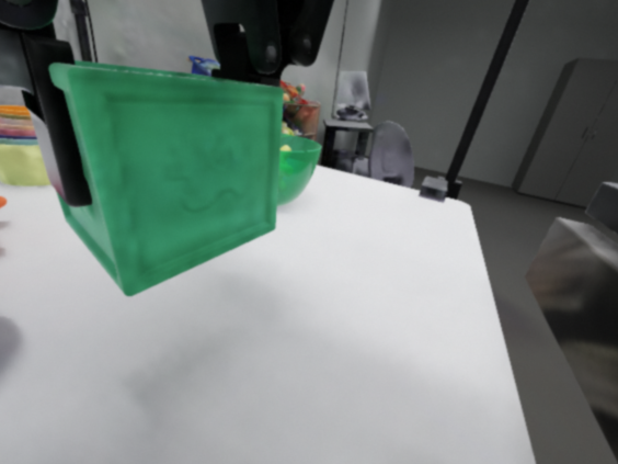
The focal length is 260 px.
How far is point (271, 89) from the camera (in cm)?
8.1
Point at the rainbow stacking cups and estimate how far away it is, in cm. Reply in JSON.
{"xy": [10, 167], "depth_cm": 28.9}
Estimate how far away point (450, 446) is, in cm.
12.1
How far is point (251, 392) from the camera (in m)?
0.131
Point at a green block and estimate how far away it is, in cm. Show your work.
Pixel: (187, 166)
Edges: (154, 286), (166, 71)
Apparent size = √((166 - 154)² + (286 - 71)²) = 215 px
True size ≈ 5.5 cm
Depth = focal length × true size / apparent size = 260 × 5.5 / 215 = 6.7 cm
